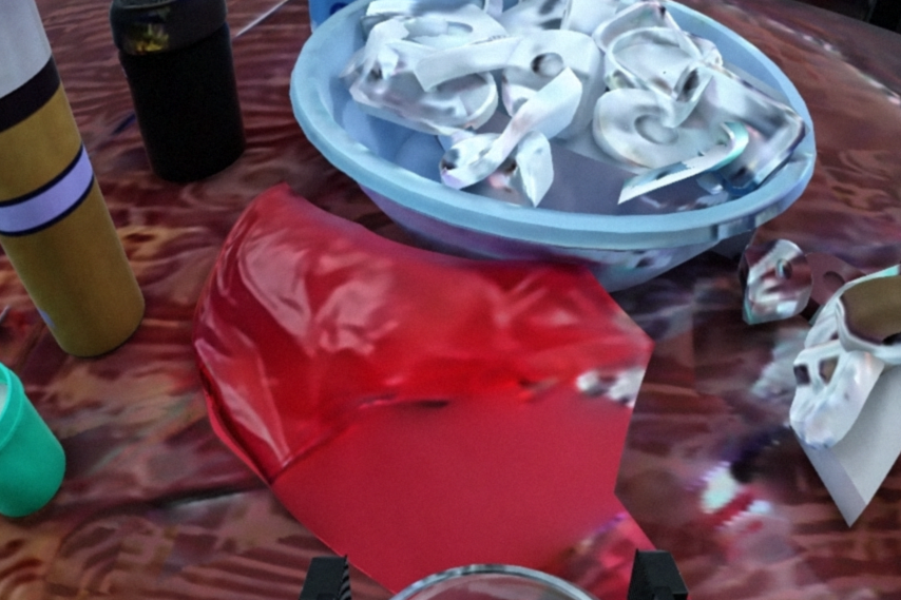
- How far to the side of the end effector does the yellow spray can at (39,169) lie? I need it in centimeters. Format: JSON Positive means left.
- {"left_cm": 21.4}
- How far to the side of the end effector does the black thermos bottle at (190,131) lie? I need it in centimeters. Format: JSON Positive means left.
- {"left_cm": 20.5}
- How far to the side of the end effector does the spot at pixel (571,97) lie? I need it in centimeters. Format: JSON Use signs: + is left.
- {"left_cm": -5.4}
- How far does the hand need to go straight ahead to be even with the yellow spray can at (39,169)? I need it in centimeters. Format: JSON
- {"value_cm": 17.0}
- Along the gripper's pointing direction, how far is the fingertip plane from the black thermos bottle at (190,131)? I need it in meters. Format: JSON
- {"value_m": 0.360}
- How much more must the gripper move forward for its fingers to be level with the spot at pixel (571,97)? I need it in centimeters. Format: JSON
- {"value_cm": 25.4}
